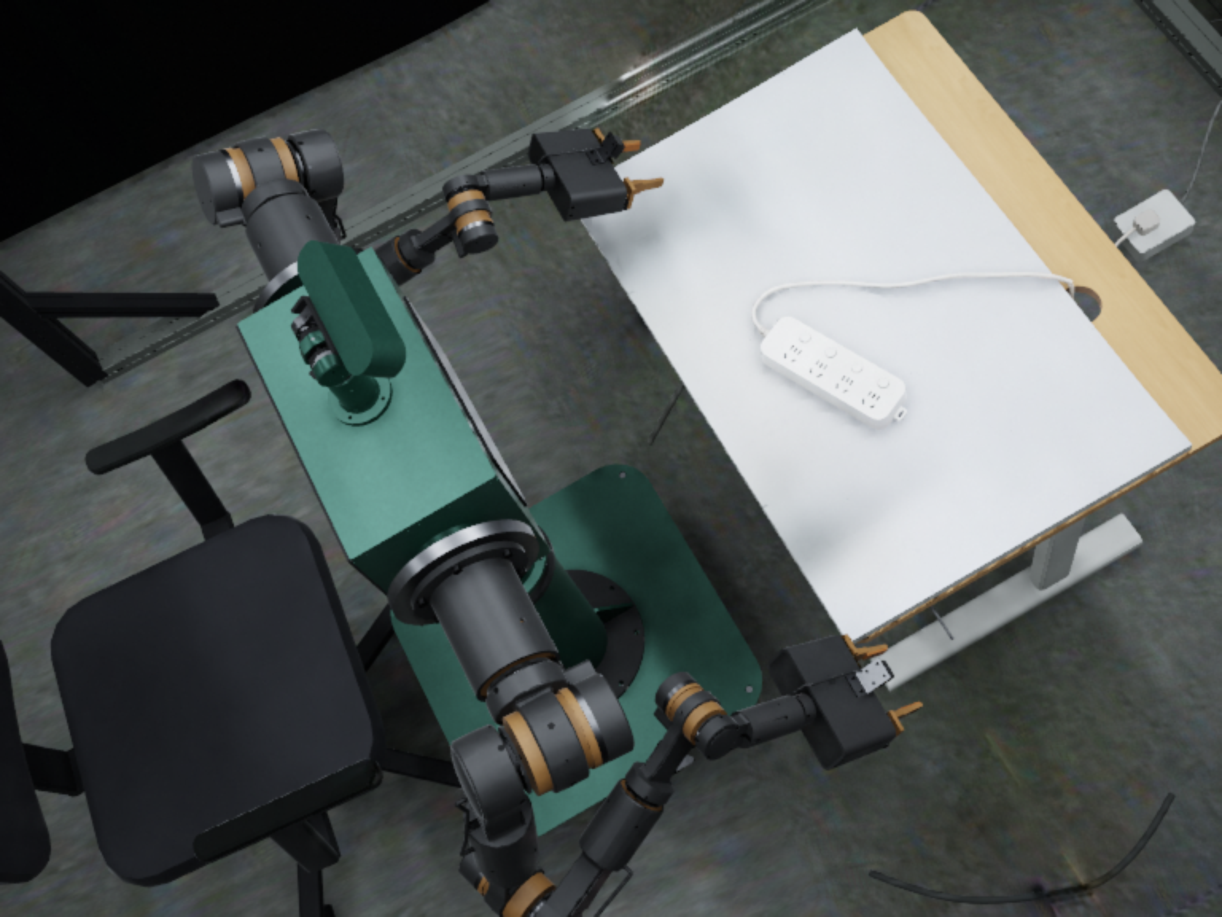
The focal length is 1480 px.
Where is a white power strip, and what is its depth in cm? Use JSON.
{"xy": [820, 376], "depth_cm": 198.8}
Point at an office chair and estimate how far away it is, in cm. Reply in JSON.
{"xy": [214, 761], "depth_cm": 219.7}
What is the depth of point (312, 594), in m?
2.268
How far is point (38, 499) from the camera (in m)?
3.028
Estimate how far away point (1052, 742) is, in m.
2.463
